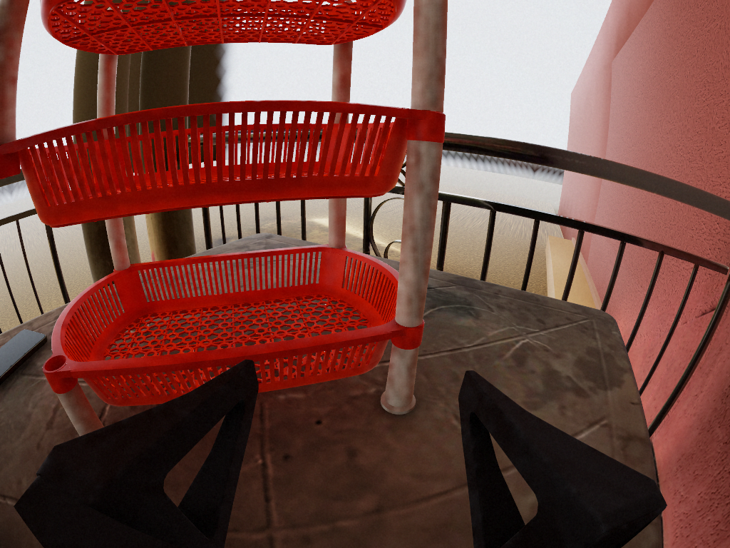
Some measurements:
Distance, the black smartphone near 10,361 to the metal railing near 546,217? A rough figure will do.
42 inches
checking depth order, the surface at 123,281 or the metal railing near 546,217 nearer the camera?
The surface at 123,281
Can you tell me whether the surface at 729,218 or the black smartphone near 10,361 is closer to the camera?
The black smartphone near 10,361
